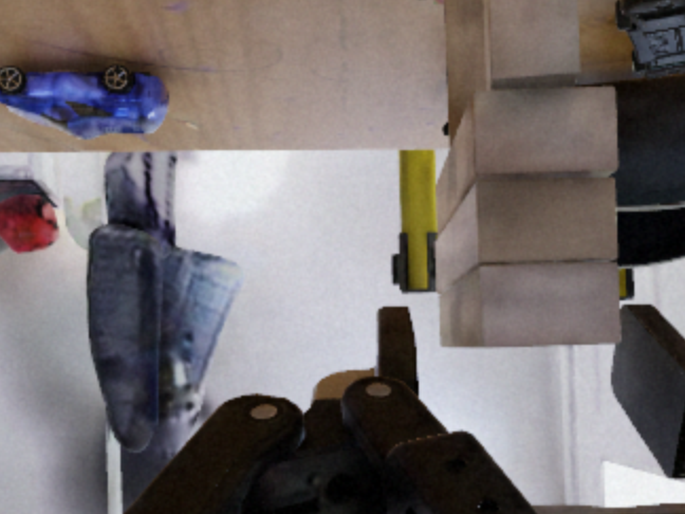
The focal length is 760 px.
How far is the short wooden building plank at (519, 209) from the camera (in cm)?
13.3
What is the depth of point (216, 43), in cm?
29.3
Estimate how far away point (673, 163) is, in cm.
32.3
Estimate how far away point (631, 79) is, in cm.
34.7
